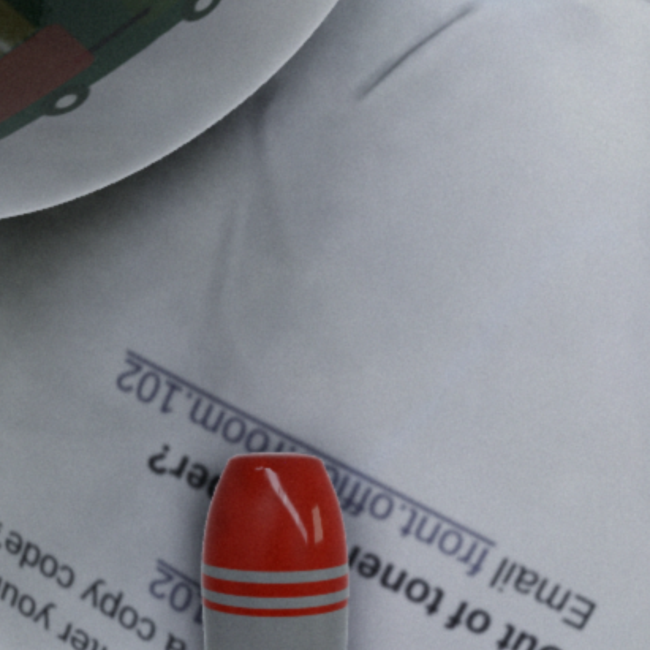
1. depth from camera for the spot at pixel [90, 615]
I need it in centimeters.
10.6 centimeters or so.
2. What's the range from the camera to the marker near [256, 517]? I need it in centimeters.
8.9 centimeters or so.
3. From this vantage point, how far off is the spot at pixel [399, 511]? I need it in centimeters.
Its depth is about 10.2 centimeters.
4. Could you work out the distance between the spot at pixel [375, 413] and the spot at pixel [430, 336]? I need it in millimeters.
My estimate is 14 millimeters.
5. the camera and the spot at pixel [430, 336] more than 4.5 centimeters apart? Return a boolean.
true
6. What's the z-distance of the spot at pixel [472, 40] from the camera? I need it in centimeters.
Around 10.7 centimeters.
